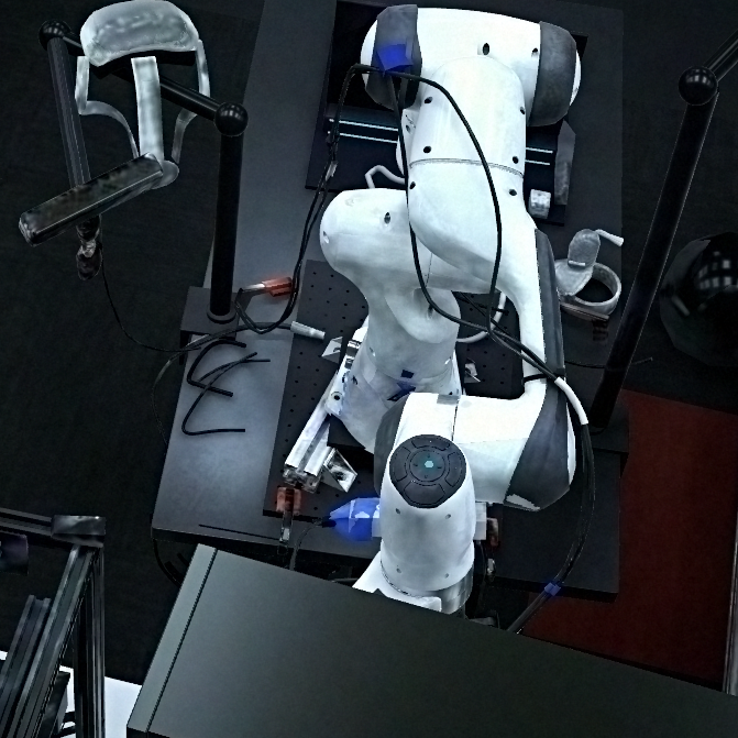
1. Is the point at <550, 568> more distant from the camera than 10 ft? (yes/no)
no
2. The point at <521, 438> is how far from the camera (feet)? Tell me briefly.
Maybe 5.3 ft.
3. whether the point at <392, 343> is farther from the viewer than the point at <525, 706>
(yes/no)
yes
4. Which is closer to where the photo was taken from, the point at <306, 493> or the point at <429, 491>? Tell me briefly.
That would be the point at <429, 491>.
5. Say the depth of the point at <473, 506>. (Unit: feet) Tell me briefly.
Roughly 5.2 ft from the viewpoint.
